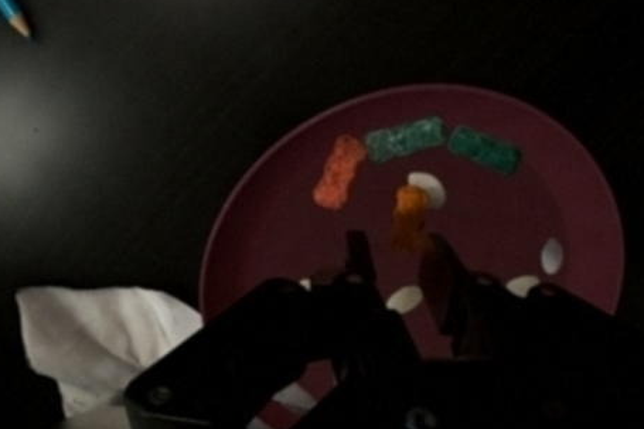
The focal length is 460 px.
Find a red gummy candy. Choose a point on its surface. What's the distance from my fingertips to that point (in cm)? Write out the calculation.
Where the fingertips would meet: pixel (391, 256), depth ≈ 16.9 cm
Red gummy candy: pixel (327, 190), depth ≈ 17.2 cm
Ahead = object depth − fingertip depth = 17.2 − 16.9 = 0.3 cm
Right of the fingertips ≈ -2.4 cm
Down from the fingertips ≈ -2.5 cm
Distance = √(ahead² + right² + down²) = √(0.3² + (-2.4)² + (-2.5)²) = 3.5 cm
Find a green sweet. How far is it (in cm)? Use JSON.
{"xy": [483, 150], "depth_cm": 16.2}
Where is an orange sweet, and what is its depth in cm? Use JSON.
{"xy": [414, 218], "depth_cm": 17.3}
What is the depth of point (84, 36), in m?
0.16
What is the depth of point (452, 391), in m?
0.09
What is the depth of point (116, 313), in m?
0.21
